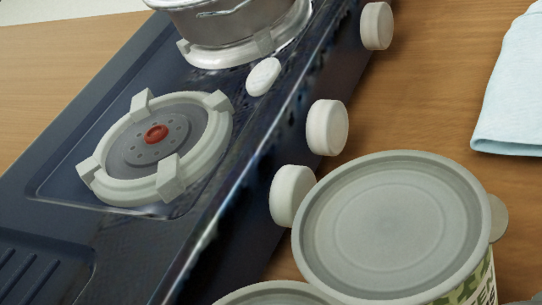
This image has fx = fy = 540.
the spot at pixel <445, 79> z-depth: 298 millimetres
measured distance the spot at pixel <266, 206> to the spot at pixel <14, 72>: 385 millimetres
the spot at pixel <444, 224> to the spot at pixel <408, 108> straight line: 132 millimetres
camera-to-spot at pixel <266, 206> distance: 241 millimetres
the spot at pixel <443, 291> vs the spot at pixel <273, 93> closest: the spot at pixel <443, 291>
